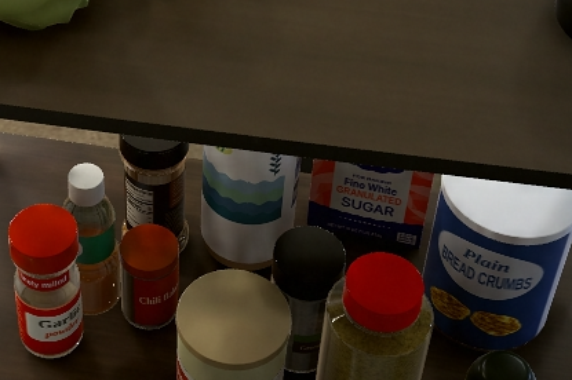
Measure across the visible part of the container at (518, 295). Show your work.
True size ~ 9.8 cm
Opposite edges: (424, 260), (553, 295)
Apparent size = sqrt((553 - 424)**2 + (295 - 260)**2) = 134 px
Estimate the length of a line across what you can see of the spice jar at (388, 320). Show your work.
True size ~ 7.3 cm
Opposite edges: (324, 312), (432, 326)
Apparent size = sqrt((432 - 324)**2 + (326 - 312)**2) = 109 px
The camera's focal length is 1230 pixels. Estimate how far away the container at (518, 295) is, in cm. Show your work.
Distance from the camera = focal length * true size / apparent size = 1230 * 9.8 / 134 = 90.0 cm
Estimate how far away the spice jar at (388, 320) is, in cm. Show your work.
Distance from the camera = focal length * true size / apparent size = 1230 * 7.3 / 109 = 82.4 cm
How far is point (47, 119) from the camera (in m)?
0.68
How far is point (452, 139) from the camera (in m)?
0.65
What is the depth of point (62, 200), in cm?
107.7
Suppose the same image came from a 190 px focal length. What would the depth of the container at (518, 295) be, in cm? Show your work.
Distance from the camera = focal length * true size / apparent size = 190 * 9.8 / 134 = 13.9 cm
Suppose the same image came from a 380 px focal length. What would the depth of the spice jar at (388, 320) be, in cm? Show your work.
Distance from the camera = focal length * true size / apparent size = 380 * 7.3 / 109 = 25.4 cm
